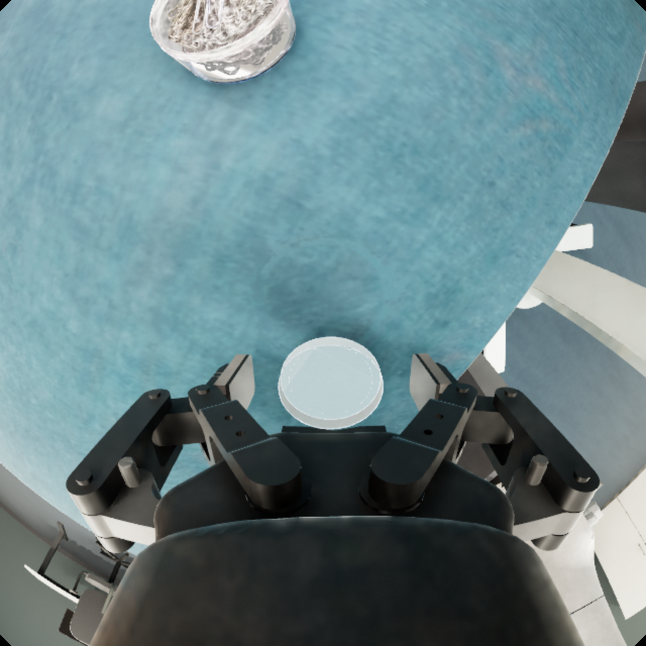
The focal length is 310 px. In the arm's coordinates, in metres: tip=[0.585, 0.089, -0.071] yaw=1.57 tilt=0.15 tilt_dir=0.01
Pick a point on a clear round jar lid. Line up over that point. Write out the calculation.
Clear round jar lid: pixel (332, 369)
Spot straight below the gripper: (331, 351)
Gap right in the image ~ 0.000 m
Gap up in the image ~ -0.012 m
Image right, in the arm's axes = (cos(yaw), sin(yaw)) = (cos(1.57), sin(1.57)) = (0.001, 1.000)
Image up, in the arm's axes = (-sin(yaw), cos(yaw)) = (-1.000, 0.001)
Move = gap right * image right + gap up * image up = 0.000 * (0.001, 1.000) + (-0.012) * (-1.000, 0.001) = (0.012, 0.000) m
Target = tip + move = (0.585, 0.089) + (0.012, 0.000) = (0.597, 0.089) m
Distance to move = sqrt(0.012**2 + 0.000**2) = 0.012 m
Lined up already (within 0.02 m)? 0.012 < 0.02, so yes
